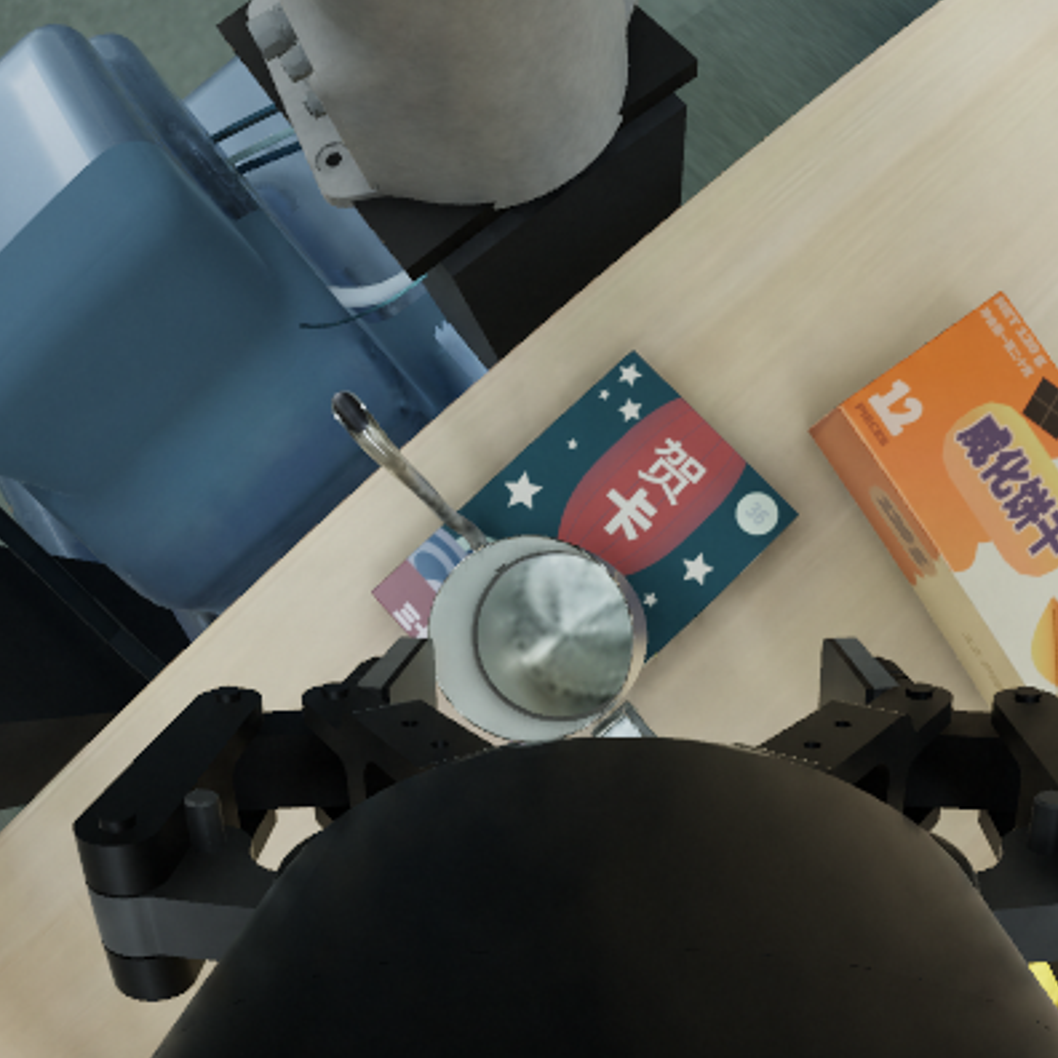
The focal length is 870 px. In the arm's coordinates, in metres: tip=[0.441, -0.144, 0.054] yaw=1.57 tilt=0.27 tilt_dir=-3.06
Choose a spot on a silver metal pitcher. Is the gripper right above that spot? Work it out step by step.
Silver metal pitcher: at (573, 634)
Going straight down, the gripper lands at: (633, 663)
Gap right in the image ≈ -0.024 m
Gap up in the image ≈ 0.007 m
Image right, in the arm's axes = (cos(yaw), sin(yaw)) = (cos(1.57), sin(1.57)) = (0.001, 1.000)
Image up, in the arm's axes = (-sin(yaw), cos(yaw)) = (-1.000, 0.001)
Move = gap right × image right + gap up × image up = -0.024 × (0.001, 1.000) + 0.007 × (-1.000, 0.001) = (-0.007, -0.024) m
Target = tip + move = (0.441, -0.144) + (-0.007, -0.024) = (0.434, -0.168) m
Distance to move = √((-0.007)² + (-0.024)²) = 0.025 m
Lined up (within 0.02 m)? 0.025 ≥ 0.02, so no
